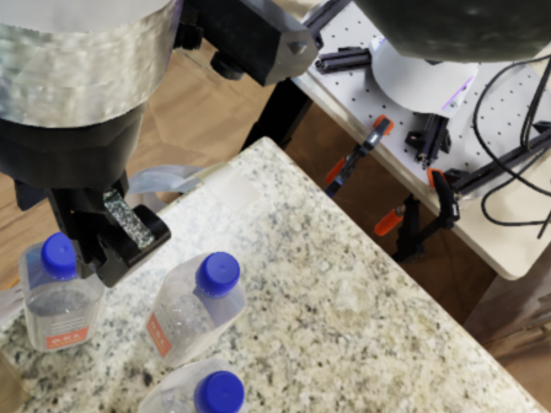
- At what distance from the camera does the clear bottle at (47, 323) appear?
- Roughly 40.5 centimeters.
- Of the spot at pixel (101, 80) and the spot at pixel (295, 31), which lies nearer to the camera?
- The closer one is the spot at pixel (101, 80).
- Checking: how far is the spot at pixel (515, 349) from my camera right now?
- It's roughly 118.2 centimeters from the lens.
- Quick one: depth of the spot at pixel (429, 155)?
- About 86.9 centimeters.
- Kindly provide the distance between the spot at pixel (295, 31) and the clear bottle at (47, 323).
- Looks like 30.5 centimeters.
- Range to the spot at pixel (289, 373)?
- 56.9 centimeters from the camera.
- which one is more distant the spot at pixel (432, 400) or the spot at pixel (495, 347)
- That would be the spot at pixel (495, 347).
